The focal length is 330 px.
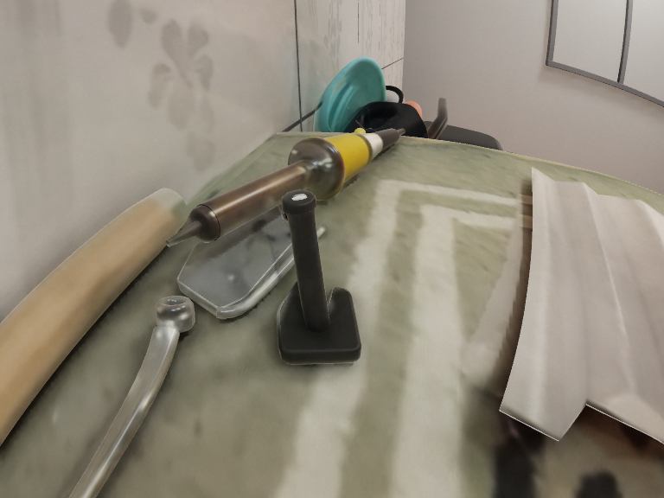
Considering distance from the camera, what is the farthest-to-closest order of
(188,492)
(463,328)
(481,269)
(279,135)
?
(279,135) → (481,269) → (463,328) → (188,492)

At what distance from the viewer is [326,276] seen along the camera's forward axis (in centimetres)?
12.7

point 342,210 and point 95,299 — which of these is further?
point 342,210

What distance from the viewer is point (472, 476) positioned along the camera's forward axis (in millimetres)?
64

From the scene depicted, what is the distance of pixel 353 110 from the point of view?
1.327 ft

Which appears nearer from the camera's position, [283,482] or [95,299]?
[283,482]

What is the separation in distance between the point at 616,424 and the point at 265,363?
0.372ft

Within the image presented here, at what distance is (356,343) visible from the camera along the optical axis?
9.1 centimetres

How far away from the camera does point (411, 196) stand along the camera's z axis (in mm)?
185

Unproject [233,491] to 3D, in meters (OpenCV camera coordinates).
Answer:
(-0.023, 0.057, 0.062)

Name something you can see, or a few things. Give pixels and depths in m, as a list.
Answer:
- soldering iron (337,166): 0.158 m
- wooden dowel (135,233): 0.111 m

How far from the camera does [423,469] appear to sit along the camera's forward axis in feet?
0.221

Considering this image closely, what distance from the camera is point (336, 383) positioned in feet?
0.292

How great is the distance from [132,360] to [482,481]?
10.7cm

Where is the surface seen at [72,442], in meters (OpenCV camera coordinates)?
(-0.073, 0.054, 0.062)

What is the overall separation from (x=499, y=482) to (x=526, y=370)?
1.24 inches

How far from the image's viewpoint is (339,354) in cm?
8.9

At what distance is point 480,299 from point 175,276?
11.9cm
